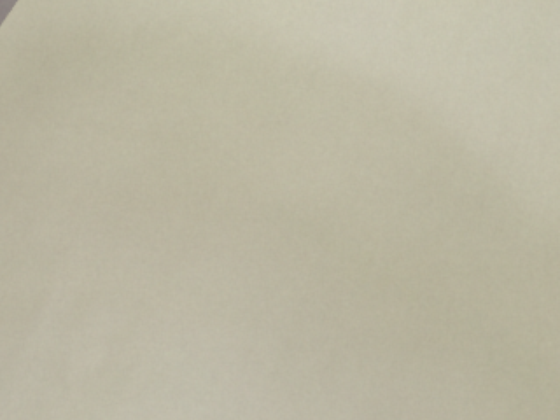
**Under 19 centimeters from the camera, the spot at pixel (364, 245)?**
No.

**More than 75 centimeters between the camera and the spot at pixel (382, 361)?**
No.

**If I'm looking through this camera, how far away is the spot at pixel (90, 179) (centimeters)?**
48.6 centimeters from the camera.

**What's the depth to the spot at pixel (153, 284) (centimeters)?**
Roughly 44.9 centimeters.

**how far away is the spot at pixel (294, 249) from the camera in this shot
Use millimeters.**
Its depth is about 457 millimeters.

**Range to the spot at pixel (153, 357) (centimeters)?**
42.8 centimeters, roughly.

